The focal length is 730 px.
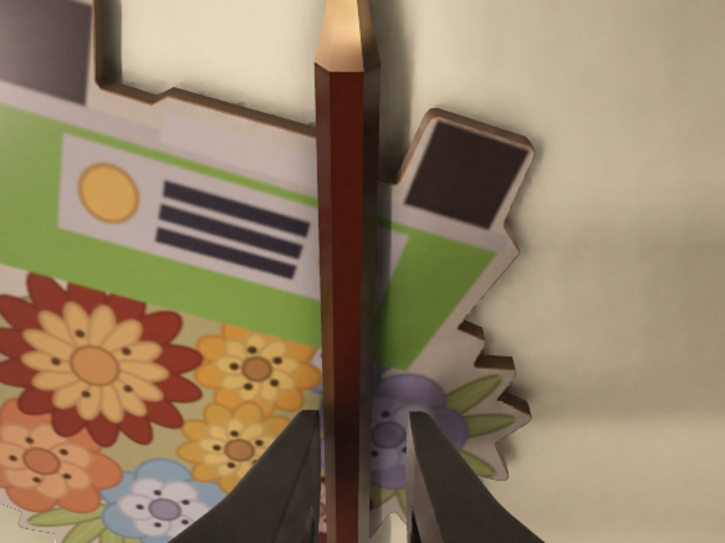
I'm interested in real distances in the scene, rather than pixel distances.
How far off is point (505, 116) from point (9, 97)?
0.062 m

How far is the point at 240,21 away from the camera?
0.087m

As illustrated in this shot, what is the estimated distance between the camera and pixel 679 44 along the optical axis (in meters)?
0.088

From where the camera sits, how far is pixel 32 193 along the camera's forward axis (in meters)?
0.096

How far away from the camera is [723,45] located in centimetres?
8.8

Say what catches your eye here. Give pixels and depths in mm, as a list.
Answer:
- dark brown pencil (346,436): 113 mm

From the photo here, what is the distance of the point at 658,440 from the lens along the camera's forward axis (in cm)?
12.7

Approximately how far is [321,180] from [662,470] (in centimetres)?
8.5

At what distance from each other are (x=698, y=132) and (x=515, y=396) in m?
0.050

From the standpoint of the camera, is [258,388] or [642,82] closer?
[642,82]

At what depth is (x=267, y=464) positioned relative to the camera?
0.089 m

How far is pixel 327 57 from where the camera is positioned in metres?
0.080

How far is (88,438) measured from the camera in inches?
4.84

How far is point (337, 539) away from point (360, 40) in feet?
0.284

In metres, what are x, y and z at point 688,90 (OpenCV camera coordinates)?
(0.041, -0.023, 0.091)

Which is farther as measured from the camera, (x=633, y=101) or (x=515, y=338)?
(x=515, y=338)

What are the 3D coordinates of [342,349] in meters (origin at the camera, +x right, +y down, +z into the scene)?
(-0.003, 0.011, 0.103)
